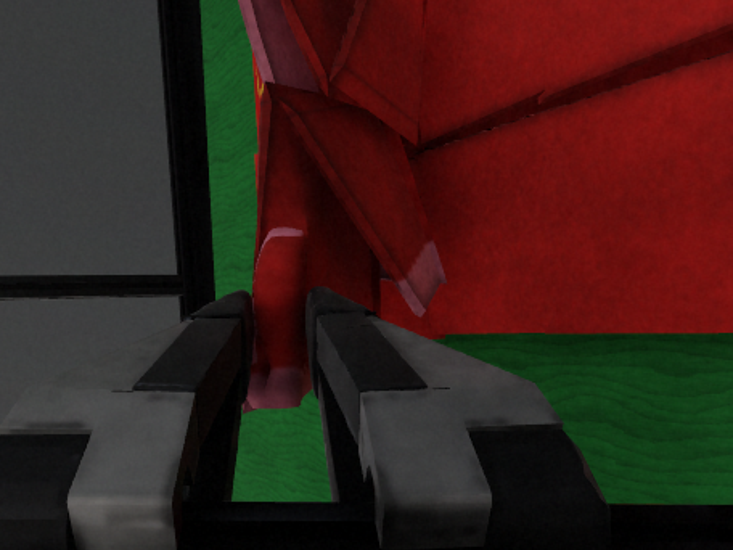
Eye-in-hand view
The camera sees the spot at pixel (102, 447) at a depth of 3 in.
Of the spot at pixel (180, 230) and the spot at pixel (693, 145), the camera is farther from the spot at pixel (180, 230).
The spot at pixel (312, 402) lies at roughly 15 in from the camera.
